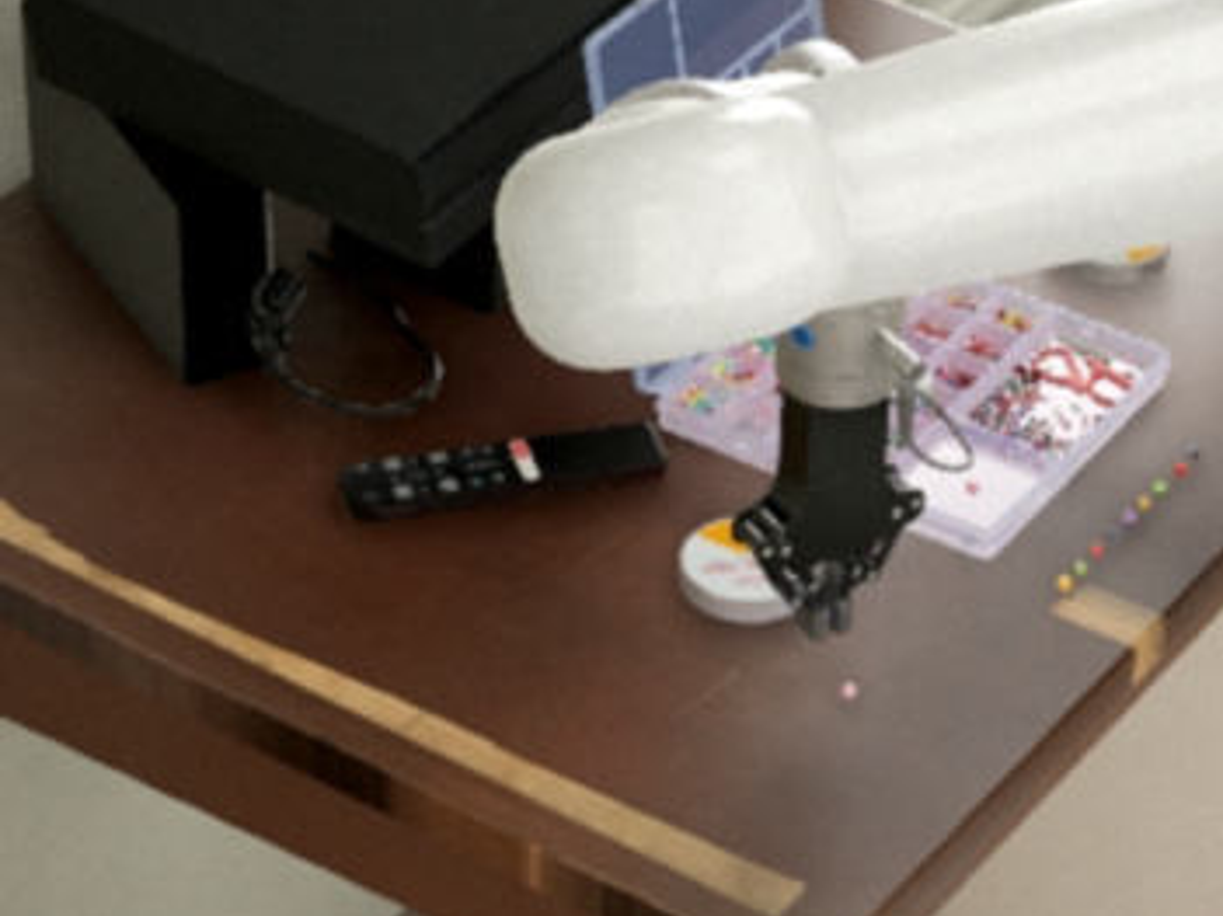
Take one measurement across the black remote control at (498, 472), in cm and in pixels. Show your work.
Physical span: about 16.1 cm
Opposite edges: (341, 495), (662, 449)
Span in pixels = sqrt((662 - 341)^2 + (495 - 449)^2) = 324 px
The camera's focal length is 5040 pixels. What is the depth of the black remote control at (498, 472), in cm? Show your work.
Distance = focal length * physical span / span in pixels = 5040 * 16.1 / 324 = 250.4 cm
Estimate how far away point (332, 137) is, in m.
2.405
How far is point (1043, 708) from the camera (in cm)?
237.0
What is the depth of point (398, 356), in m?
2.556
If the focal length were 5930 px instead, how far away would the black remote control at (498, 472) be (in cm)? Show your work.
Distance = focal length * physical span / span in pixels = 5930 * 16.1 / 324 = 294.7 cm
